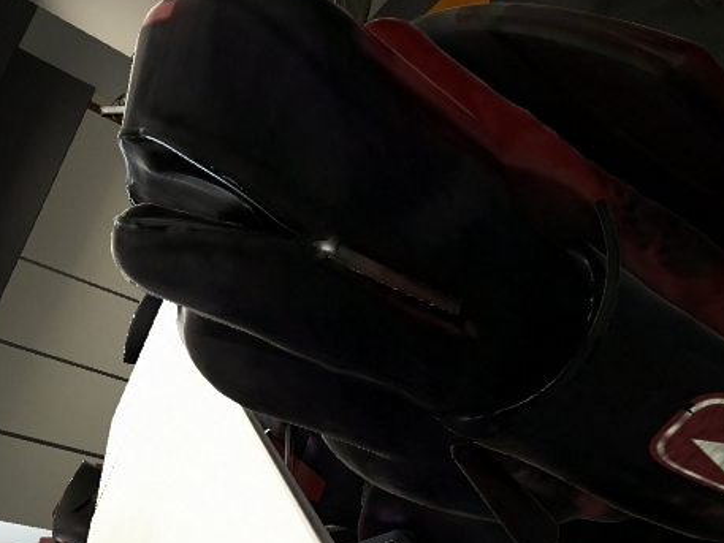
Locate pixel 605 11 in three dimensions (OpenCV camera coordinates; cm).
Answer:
(65.9, -72.2, 145.6)

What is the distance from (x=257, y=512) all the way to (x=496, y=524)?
262 millimetres

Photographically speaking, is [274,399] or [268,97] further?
[274,399]

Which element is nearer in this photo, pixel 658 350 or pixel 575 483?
pixel 658 350

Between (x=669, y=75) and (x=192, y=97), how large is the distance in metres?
0.171

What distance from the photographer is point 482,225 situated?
242 mm

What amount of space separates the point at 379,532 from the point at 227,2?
0.613 meters

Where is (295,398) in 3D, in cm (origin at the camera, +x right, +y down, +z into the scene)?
(-3.9, 7.2, 24.1)

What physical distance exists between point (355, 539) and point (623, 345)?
1.341m

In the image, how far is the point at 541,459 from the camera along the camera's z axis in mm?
249

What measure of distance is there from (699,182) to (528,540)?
8.65 inches

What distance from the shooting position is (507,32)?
0.757 feet

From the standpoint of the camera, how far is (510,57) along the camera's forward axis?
0.256 m

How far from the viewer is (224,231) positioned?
19.5cm

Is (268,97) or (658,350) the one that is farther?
(658,350)

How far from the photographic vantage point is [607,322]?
0.227 meters

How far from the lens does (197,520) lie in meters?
0.453

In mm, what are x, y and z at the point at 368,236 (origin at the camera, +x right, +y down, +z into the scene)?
(0, -16, 215)

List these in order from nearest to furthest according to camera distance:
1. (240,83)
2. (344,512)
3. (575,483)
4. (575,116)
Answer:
1. (240,83)
2. (575,483)
3. (575,116)
4. (344,512)

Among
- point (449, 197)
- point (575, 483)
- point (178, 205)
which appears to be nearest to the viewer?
point (449, 197)

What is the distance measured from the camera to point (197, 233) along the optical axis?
0.194 meters

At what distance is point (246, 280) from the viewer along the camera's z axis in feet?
0.649

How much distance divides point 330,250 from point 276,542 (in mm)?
235
